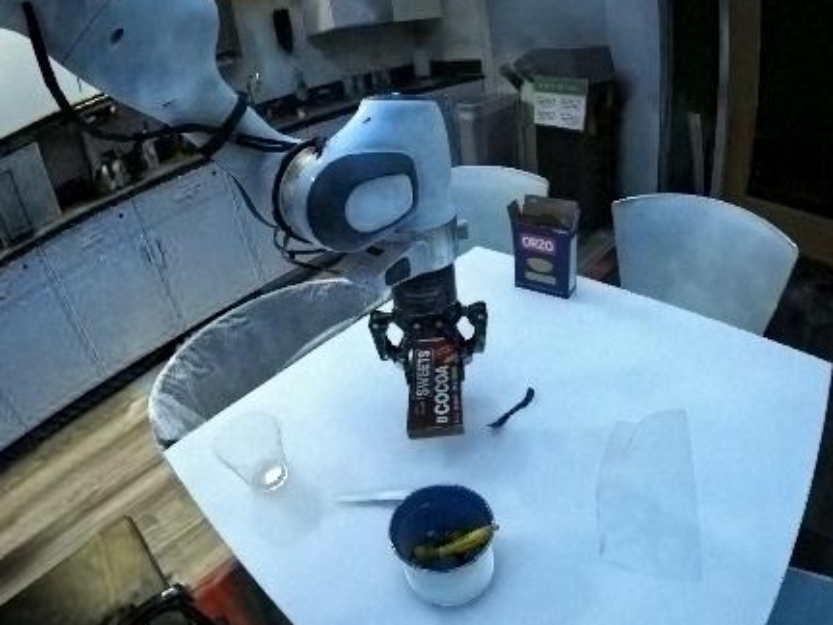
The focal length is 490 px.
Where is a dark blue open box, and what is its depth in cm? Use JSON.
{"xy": [544, 244], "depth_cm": 81.5}
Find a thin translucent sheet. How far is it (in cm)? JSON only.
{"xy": [646, 531], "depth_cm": 46.1}
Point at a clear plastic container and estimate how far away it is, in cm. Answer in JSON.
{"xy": [251, 448], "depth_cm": 60.4}
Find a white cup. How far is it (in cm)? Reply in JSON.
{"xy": [419, 517], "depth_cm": 46.7}
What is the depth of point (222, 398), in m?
1.00
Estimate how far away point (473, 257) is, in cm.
102.3
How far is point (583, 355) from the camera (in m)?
0.72
